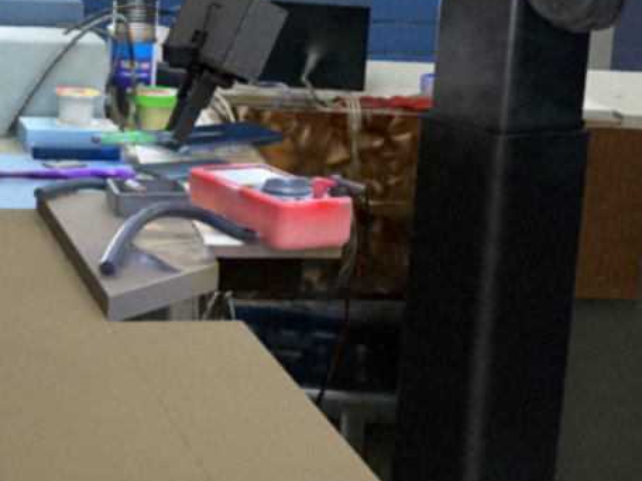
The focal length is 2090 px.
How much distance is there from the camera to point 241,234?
187.4 centimetres

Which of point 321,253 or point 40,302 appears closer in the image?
point 40,302

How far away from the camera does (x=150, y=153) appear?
231.7 cm

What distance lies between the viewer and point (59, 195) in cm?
198.3

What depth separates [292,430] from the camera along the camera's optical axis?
1416mm

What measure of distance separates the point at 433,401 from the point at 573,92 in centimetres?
42.3

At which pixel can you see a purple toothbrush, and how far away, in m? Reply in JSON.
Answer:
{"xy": [31, 174], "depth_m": 2.126}

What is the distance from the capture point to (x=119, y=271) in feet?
5.642

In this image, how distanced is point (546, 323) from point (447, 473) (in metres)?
0.223

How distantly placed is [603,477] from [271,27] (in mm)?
1246

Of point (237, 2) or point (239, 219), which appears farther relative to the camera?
point (237, 2)

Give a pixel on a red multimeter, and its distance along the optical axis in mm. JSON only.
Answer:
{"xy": [319, 217], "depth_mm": 1918}

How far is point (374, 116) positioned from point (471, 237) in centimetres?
46.2

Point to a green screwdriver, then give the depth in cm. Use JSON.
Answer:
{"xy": [148, 137], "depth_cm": 220.0}

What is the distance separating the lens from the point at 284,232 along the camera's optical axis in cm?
190.4

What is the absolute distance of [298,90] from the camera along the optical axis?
10.014 feet

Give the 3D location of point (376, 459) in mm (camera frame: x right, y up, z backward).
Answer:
(81, -323, -3084)

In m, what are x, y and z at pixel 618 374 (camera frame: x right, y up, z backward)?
(0.444, -0.200, -3.121)

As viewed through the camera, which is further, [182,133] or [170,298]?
[182,133]

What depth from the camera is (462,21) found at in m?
2.527
